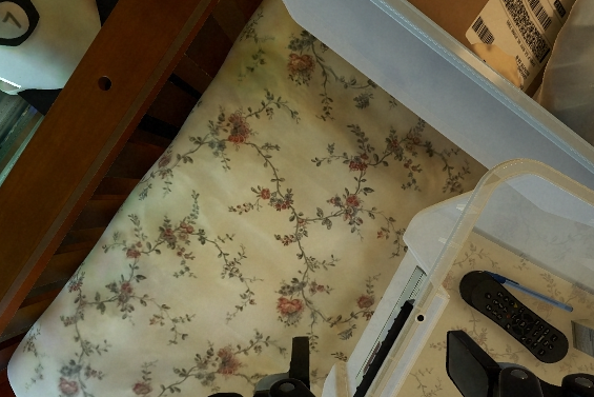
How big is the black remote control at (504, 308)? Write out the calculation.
True span ≈ 19.8 cm
Opposite edges: (463, 276), (564, 356)
Span in pixels = sqrt((564 - 463)^2 + (356 - 276)^2) = 129 px
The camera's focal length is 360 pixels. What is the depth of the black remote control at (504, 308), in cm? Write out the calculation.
Depth = focal length * true span / span in pixels = 360 * 19.8 / 129 = 55.3 cm
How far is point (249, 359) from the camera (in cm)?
51.8
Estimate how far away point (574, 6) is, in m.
0.335
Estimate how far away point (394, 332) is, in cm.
24.9
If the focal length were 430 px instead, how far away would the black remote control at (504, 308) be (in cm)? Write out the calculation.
Depth = focal length * true span / span in pixels = 430 * 19.8 / 129 = 66.0 cm
